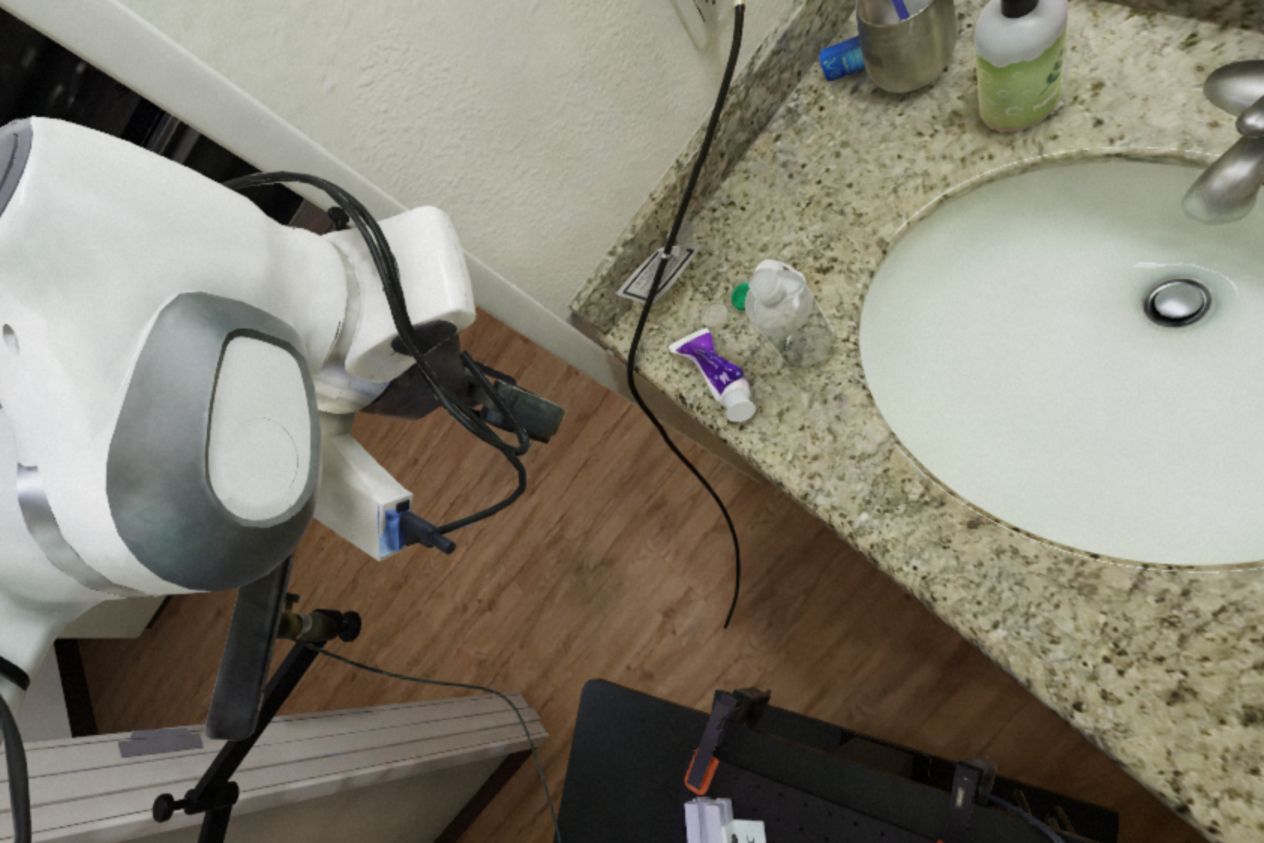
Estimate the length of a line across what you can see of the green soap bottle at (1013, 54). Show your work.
Real size ≈ 7.7 cm
Endpoints: (976, 51), (1064, 58)
Apparent size = √((1064 − 976)² + (58 − 51)²) = 88 px
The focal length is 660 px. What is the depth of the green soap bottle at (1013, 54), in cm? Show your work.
Depth = focal length × real size / apparent size = 660 × 7.7 / 88 = 57.8 cm
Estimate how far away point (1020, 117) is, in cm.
63.0
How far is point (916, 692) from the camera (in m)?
1.295
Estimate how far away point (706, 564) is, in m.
1.586
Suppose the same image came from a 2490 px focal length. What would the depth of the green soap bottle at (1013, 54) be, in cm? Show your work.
Depth = focal length × real size / apparent size = 2490 × 7.7 / 88 = 217.9 cm
